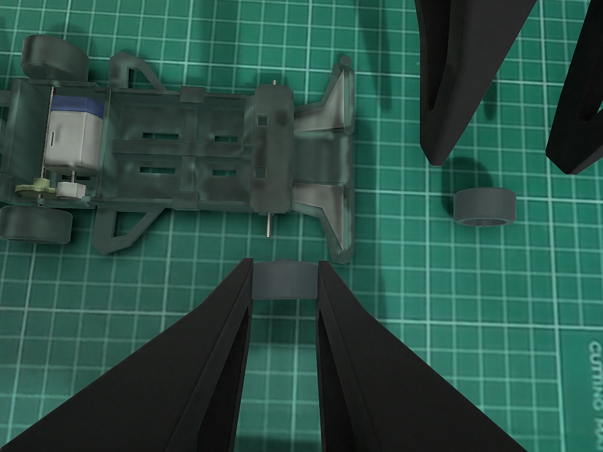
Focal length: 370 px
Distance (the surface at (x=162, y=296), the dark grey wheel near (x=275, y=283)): 2.3 in.
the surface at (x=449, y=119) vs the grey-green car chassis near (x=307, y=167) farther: The grey-green car chassis near (x=307, y=167).
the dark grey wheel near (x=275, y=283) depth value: 4.2 in.
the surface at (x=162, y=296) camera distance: 5.6 in.
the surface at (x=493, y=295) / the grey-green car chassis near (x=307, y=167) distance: 3.5 in.
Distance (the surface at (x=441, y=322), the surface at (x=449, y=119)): 3.2 in.
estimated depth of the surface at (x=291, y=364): 5.5 in.
